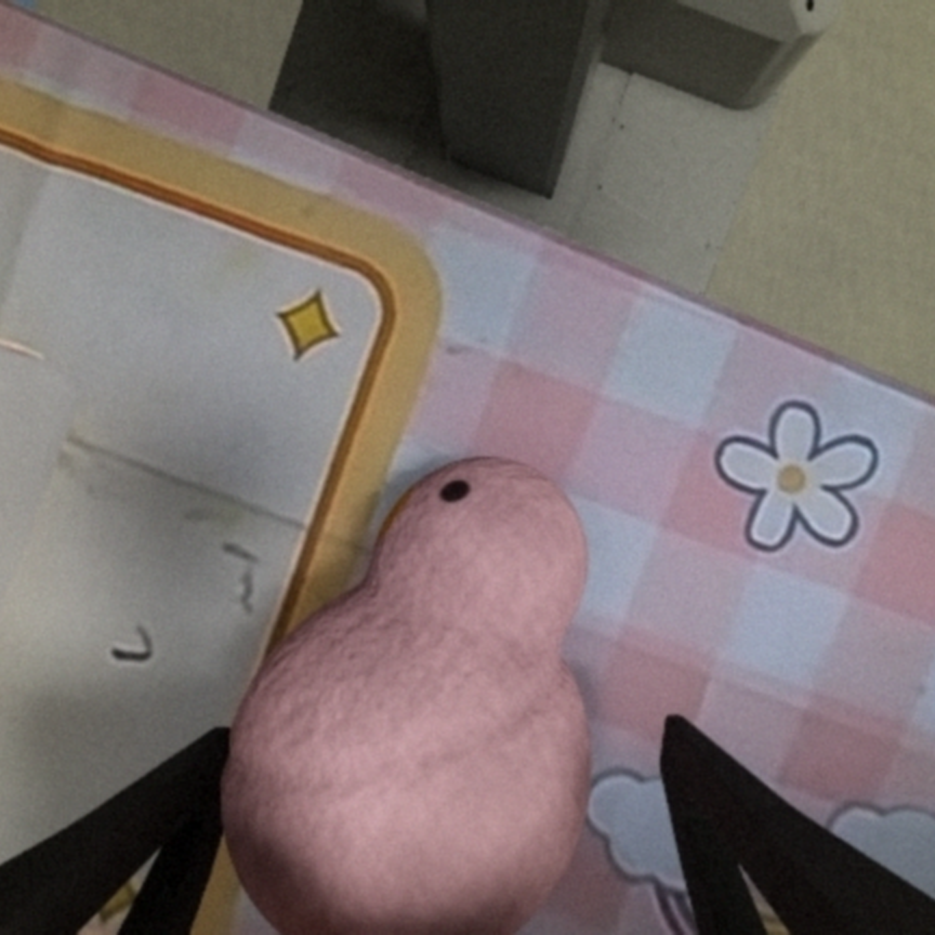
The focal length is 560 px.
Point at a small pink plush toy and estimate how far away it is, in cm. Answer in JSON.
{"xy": [427, 825], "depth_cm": 8.1}
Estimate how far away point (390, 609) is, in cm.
9.9
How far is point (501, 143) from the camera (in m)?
0.52
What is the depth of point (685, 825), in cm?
10.1
